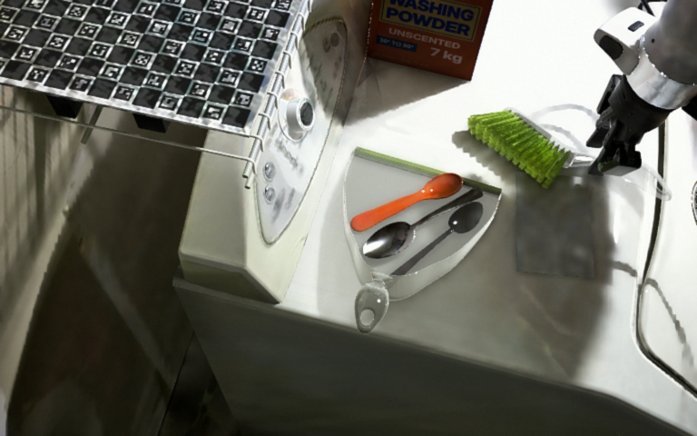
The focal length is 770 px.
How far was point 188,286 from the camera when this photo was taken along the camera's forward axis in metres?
0.97

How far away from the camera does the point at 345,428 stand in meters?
1.40

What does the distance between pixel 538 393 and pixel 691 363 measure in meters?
0.21

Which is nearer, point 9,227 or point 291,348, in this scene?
point 9,227

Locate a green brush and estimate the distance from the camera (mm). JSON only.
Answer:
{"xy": [502, 132], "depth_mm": 1055}

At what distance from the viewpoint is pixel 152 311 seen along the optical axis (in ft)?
5.05

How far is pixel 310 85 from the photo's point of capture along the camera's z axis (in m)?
1.01

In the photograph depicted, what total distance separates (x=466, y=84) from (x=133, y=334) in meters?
0.78

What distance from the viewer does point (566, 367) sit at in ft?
3.05

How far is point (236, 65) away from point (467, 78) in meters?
0.53

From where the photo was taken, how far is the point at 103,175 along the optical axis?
1169 mm

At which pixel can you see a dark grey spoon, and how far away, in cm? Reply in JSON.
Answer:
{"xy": [456, 222], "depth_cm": 101.4}

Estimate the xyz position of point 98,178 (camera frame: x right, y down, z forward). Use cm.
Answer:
(-37.3, -5.9, 115.2)

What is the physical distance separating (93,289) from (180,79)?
651 millimetres

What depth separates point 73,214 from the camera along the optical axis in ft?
3.60

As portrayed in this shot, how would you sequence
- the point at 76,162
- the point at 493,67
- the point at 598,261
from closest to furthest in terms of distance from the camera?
the point at 598,261 → the point at 76,162 → the point at 493,67

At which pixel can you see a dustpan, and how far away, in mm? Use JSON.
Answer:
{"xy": [374, 190], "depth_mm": 1037}

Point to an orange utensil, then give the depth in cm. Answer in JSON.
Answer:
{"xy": [453, 181], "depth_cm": 104.1}

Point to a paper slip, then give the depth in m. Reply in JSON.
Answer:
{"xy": [550, 238], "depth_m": 1.009}

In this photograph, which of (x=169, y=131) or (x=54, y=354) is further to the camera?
(x=169, y=131)

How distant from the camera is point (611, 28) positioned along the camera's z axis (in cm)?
87.8

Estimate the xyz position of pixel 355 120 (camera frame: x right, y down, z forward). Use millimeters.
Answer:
(10, -138, 1094)
